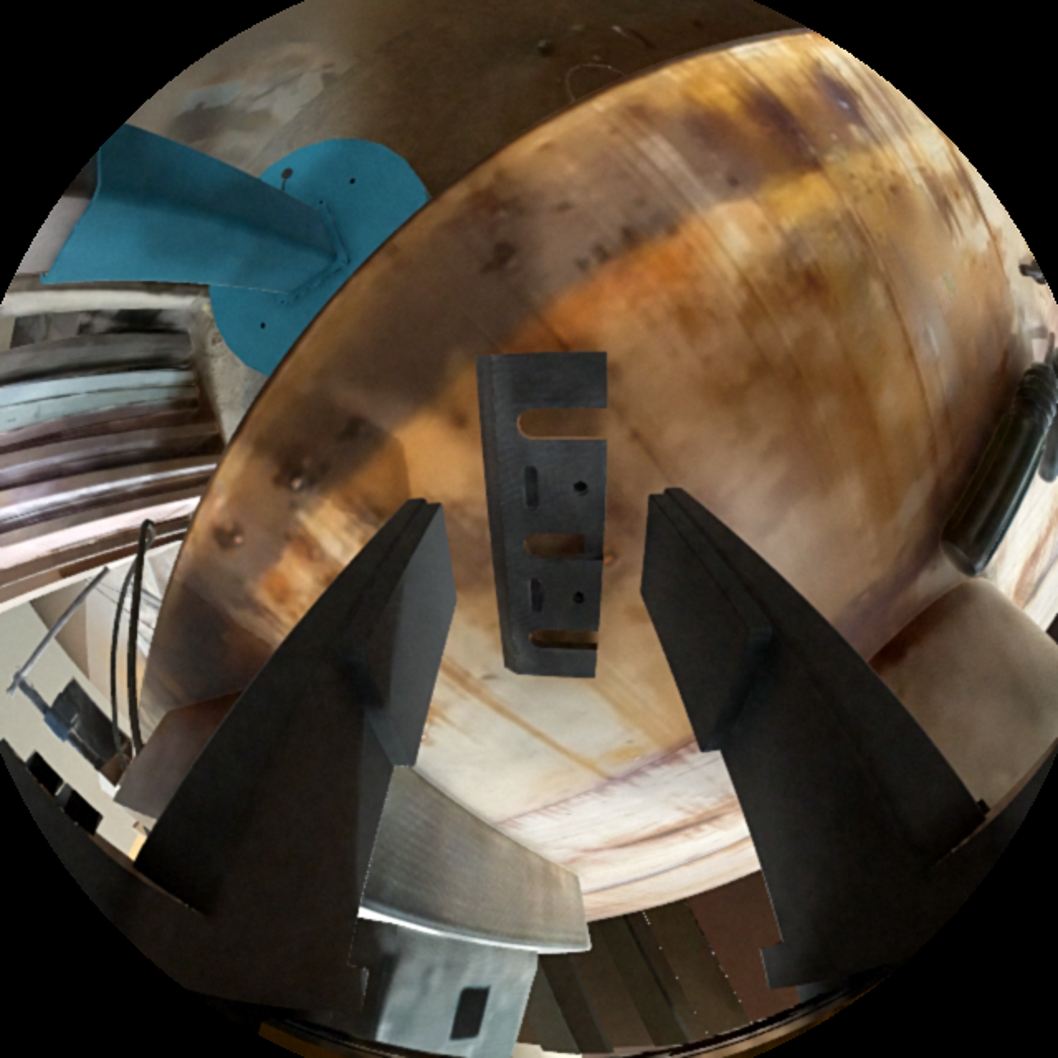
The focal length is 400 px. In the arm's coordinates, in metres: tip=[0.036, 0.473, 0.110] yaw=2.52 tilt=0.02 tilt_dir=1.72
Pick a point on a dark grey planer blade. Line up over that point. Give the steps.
Dark grey planer blade: pixel (543, 470)
Spot straight below the gripper: (545, 525)
Offset right in the picture ≈ 0.000 m
Offset up in the picture ≈ 0.012 m
Picture right, in the arm's axes = (cos(yaw), sin(yaw)) = (cos(2.52), sin(2.52)) = (-0.813, 0.582)
Picture up, in the arm's axes = (-sin(yaw), cos(yaw)) = (-0.582, -0.813)
Move = offset right · picture right + offset up · picture up = 0.000 · (-0.813, 0.582) + 0.012 · (-0.582, -0.813) = (-0.007, -0.010) m
Goal = tip + move = (0.036, 0.473) + (-0.007, -0.010) = (0.029, 0.463) m
Distance to move = √((-0.007)² + (-0.010)²) = 0.012 m
Lined up already (within 0.02 m)? 0.012 < 0.02, so yes
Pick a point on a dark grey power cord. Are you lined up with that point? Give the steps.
Dark grey power cord: pixel (133, 698)
Spot straight below the gripper: (545, 525)
Offset right in the picture ≈ -0.247 m
Offset up in the picture ≈ -0.100 m
Picture right, in the arm's axes = (cos(yaw), sin(yaw)) = (cos(2.52), sin(2.52)) = (-0.813, 0.582)
Picture up, in the arm's axes = (-sin(yaw), cos(yaw)) = (-0.582, -0.813)
Move = offset right · picture right + offset up · picture up = -0.247 · (-0.813, 0.582) + (-0.100) · (-0.582, -0.813) = (0.259, -0.062) m
Goal = tip + move = (0.036, 0.473) + (0.259, -0.062) = (0.295, 0.411) m
Distance to move = √(0.259² + (-0.062)²) = 0.266 m
Lined up (within 0.02 m)? 0.266 ≥ 0.02, so no
